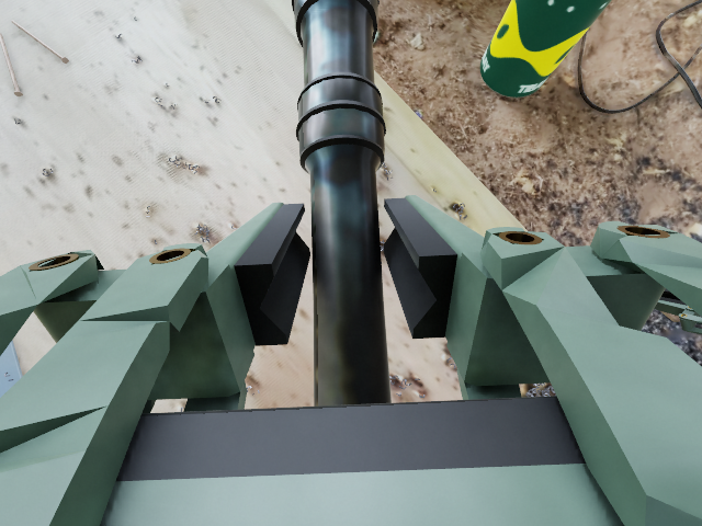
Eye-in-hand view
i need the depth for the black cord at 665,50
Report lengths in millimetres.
666
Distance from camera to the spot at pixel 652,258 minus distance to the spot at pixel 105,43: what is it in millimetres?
-157
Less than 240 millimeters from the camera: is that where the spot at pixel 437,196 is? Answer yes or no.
yes
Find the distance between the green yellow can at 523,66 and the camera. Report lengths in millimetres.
599
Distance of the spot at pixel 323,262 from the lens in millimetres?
84
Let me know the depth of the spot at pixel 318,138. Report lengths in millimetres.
89
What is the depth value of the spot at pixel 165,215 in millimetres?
167
